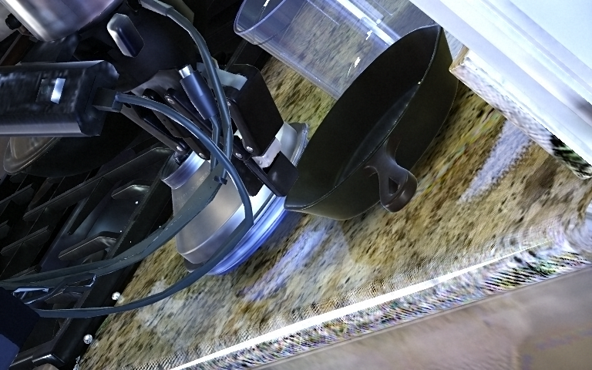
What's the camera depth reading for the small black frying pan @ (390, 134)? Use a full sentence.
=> The small black frying pan @ (390, 134) appears at a camera distance of 1.55 m.
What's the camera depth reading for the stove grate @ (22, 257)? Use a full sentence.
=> The stove grate @ (22, 257) appears at a camera distance of 2.29 m.
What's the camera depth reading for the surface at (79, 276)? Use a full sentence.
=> The surface at (79, 276) appears at a camera distance of 1.36 m.
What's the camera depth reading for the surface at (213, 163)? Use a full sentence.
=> The surface at (213, 163) appears at a camera distance of 1.36 m.
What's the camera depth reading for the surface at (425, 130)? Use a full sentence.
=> The surface at (425, 130) appears at a camera distance of 1.57 m.
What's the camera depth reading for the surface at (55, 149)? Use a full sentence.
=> The surface at (55, 149) appears at a camera distance of 2.13 m.
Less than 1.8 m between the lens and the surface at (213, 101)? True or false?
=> true
